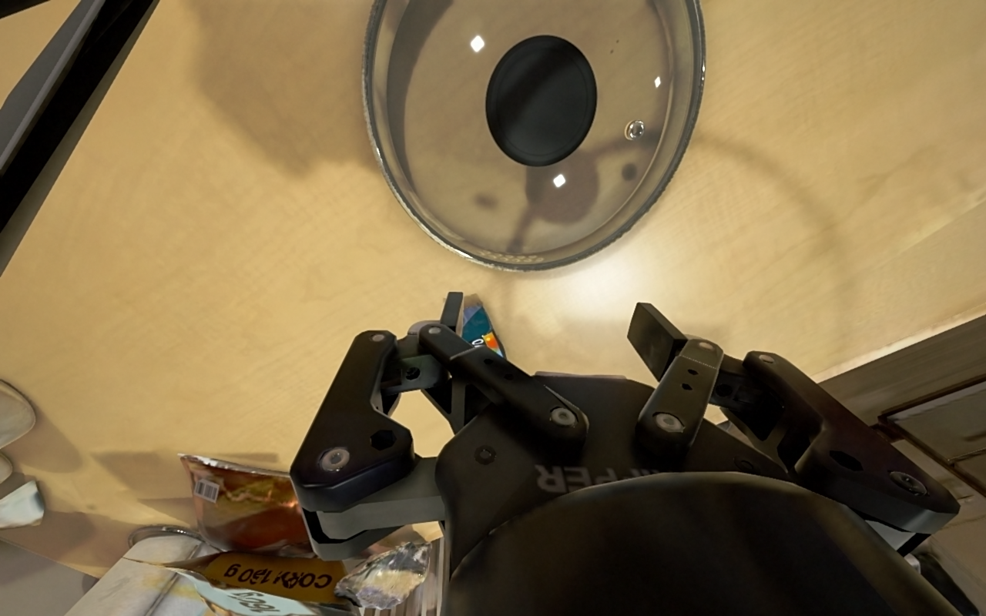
Question: Am I to the right of pixel (x=935, y=144), meaning I should slide left? Yes or no?
Answer: No

Question: Report the horizontal and vertical correction that brings the gripper in line with pixel (x=283, y=160).
Answer: Left 18.6 cm / up 6.9 cm

Question: Check the distance from my fingertips to pixel (x=670, y=210).
Answer: 15.8 cm

Question: how much further does the gripper need to advance to be level with pixel (x=935, y=144)
Answer: 9.9 cm

